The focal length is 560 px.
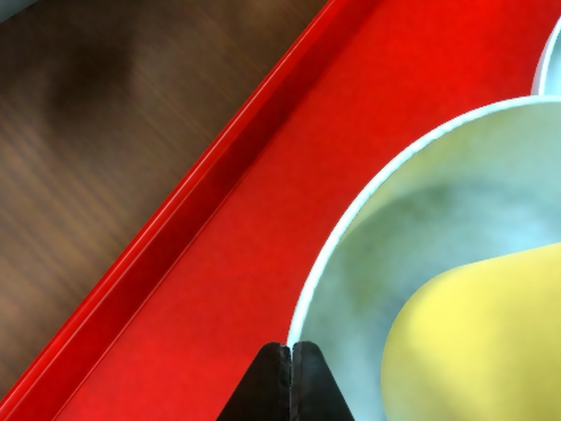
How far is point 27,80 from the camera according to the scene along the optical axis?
21.2 centimetres

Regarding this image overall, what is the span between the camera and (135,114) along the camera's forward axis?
0.716ft

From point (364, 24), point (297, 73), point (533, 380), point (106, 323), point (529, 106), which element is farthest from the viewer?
point (364, 24)

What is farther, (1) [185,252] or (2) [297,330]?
(1) [185,252]

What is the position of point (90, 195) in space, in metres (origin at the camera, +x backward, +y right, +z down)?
(-0.211, -0.071, -0.006)

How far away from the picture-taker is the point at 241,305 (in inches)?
8.30

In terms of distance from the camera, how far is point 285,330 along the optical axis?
21.3 cm

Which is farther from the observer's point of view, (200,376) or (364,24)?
(364,24)

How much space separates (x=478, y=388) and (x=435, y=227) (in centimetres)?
6.8

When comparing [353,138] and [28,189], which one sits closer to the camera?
[28,189]

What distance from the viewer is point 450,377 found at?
3.78 inches

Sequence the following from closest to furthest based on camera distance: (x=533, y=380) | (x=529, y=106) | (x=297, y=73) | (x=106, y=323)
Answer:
(x=533, y=380)
(x=529, y=106)
(x=106, y=323)
(x=297, y=73)

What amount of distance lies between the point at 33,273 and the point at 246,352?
0.271ft

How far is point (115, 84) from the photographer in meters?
0.22

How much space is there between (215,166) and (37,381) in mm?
92

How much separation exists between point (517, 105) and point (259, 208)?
126mm

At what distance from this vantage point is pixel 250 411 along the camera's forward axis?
2.78 inches

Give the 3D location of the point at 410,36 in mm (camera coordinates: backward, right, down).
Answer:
(-241, 56, -75)

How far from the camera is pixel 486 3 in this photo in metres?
0.25

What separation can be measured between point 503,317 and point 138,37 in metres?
0.18

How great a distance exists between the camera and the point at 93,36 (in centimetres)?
21.9

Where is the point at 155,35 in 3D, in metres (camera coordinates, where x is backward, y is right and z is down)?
(-0.224, -0.050, -0.070)
